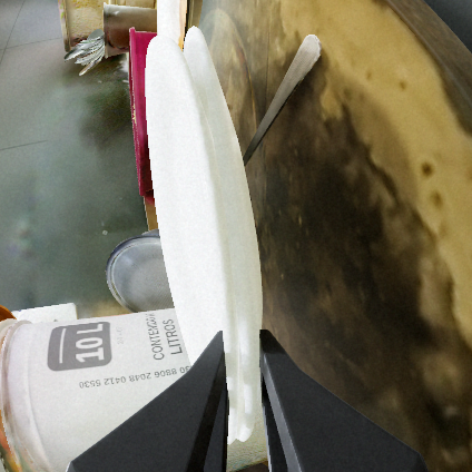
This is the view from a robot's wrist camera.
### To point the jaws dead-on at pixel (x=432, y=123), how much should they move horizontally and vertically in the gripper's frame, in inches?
2.5 in to the right, 2.9 in up

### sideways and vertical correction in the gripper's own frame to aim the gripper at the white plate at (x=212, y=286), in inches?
0.6 in to the left, 0.4 in down

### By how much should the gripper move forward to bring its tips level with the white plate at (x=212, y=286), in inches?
~2.1 in

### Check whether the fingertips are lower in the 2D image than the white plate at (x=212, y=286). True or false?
True

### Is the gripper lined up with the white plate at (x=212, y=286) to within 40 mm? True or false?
True

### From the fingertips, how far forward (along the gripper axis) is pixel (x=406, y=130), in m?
~0.026 m

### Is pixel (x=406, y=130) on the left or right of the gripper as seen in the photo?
Right

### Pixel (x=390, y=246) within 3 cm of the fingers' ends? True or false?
False

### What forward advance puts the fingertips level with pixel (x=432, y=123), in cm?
~1.5 cm

